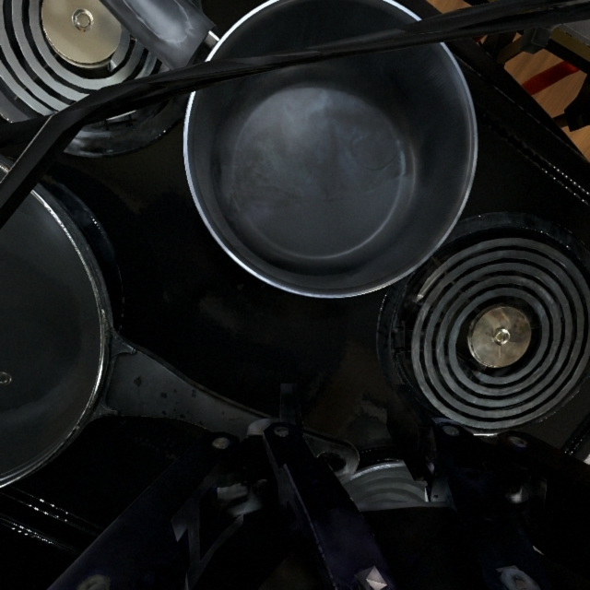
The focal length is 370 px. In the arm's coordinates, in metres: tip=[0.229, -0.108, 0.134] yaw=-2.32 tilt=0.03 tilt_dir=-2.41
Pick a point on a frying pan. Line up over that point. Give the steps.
Frying pan: at (140, 373)
Spot straight below the gripper: (302, 310)
Offset right in the picture ~ -0.126 m
Offset up in the picture ~ -0.032 m
Picture right, in the arm's axes = (cos(yaw), sin(yaw)) = (cos(-2.32), sin(-2.32)) = (-0.681, -0.732)
Picture up, in the arm's axes = (-sin(yaw), cos(yaw)) = (0.732, -0.681)
Move = offset right * picture right + offset up * picture up = -0.126 * (-0.681, -0.732) + (-0.032) * (0.732, -0.681) = (0.062, 0.114) m
New position = tip + move = (0.229, -0.108) + (0.062, 0.114) = (0.291, 0.006) m
Length of the move = sqrt(0.062**2 + 0.114**2) = 0.130 m
Lined up to begin with (within 0.02 m)? 0.130 >= 0.02, so no
